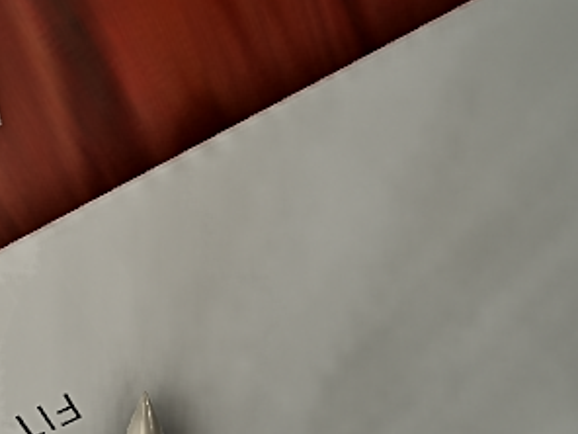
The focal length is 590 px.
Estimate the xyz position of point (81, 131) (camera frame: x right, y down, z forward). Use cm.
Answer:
(-4.1, -1.7, 11.1)

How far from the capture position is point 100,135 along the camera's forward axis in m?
0.112

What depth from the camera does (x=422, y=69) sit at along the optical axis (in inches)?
4.23

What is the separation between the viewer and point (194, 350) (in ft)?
0.356

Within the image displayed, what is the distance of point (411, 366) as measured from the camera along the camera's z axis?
122 mm

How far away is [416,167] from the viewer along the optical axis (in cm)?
11.2

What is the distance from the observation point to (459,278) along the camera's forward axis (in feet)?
0.392

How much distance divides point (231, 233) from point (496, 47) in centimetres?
4.9

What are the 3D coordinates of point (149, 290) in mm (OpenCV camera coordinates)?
(-25, 13, 103)

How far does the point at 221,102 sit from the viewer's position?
0.118 meters

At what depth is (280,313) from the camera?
0.112 metres

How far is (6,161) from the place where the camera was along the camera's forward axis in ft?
0.354

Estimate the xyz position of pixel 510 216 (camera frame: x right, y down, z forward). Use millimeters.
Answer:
(35, 1, 119)
